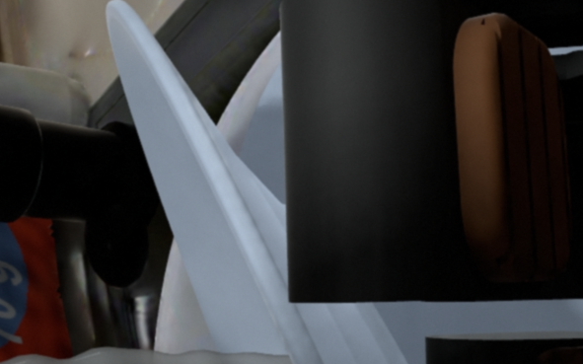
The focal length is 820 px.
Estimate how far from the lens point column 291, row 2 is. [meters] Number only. 0.052
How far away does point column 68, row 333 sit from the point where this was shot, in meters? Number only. 0.389
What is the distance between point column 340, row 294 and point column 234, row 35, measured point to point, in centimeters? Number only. 27.8
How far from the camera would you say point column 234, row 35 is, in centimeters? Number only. 31.7
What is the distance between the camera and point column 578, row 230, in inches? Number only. 2.7
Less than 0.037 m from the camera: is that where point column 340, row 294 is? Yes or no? No
